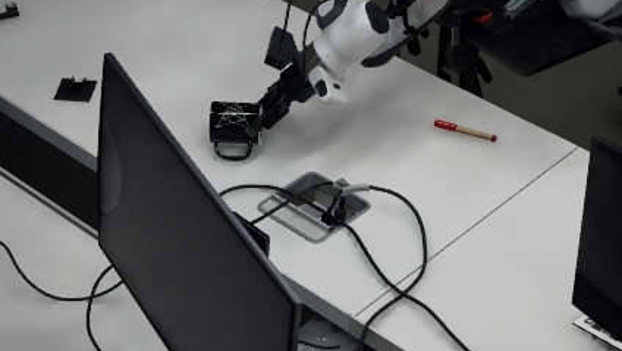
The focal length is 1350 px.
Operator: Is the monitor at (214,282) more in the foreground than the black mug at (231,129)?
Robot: yes
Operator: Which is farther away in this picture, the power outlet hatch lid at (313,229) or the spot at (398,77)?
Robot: the spot at (398,77)
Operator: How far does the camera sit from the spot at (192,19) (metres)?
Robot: 3.1 m
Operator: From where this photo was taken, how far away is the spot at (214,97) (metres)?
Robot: 2.8 m
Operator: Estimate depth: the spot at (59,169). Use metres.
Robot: 3.8 m
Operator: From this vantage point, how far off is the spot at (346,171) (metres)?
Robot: 2.6 m
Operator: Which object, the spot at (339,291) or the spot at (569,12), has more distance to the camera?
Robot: the spot at (569,12)
